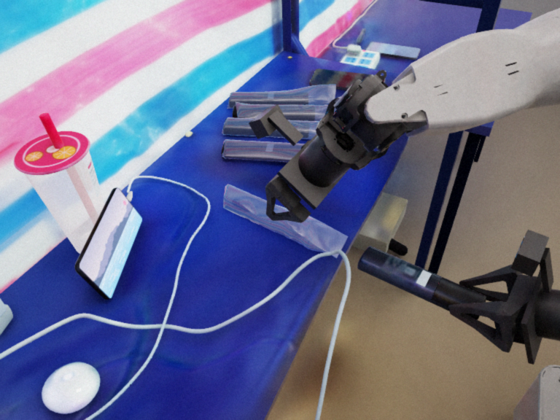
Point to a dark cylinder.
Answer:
[390, 265]

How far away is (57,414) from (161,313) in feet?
0.53

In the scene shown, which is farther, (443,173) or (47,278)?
(443,173)

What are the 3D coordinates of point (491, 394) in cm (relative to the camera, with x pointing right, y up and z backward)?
(58.3, -51.0, -129.7)

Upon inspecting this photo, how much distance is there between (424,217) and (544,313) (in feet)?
4.32

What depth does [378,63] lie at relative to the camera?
4.553 feet

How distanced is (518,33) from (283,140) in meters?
0.49

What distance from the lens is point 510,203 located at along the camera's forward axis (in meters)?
1.85

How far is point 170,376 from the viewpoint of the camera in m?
0.56

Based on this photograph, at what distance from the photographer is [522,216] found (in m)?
1.80

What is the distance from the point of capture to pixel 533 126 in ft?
7.34

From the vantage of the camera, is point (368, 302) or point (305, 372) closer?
point (305, 372)

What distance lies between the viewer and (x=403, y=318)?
148.3 centimetres

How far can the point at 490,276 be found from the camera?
23.20 inches

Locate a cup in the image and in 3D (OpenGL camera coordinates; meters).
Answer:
(56, 162), at (-0.279, 0.060, -0.586)

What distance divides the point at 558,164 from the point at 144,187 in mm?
1884

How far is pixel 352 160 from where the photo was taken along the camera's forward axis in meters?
0.55

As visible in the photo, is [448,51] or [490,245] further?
[490,245]

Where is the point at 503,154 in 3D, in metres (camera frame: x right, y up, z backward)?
(0.991, 0.244, -2.083)
